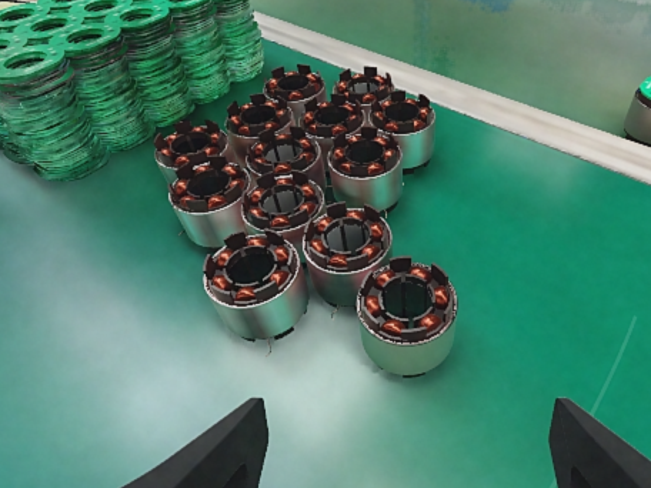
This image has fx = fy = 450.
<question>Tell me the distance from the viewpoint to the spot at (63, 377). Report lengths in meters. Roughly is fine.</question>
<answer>0.24 m</answer>
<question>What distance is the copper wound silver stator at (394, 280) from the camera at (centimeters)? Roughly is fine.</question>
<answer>20 cm</answer>
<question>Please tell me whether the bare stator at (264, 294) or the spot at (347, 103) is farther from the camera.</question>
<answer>The spot at (347, 103)</answer>
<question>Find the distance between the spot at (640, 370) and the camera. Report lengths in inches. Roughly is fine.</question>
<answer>7 in</answer>
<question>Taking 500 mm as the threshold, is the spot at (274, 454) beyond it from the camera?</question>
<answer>No</answer>
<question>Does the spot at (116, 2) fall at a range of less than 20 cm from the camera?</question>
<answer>No</answer>
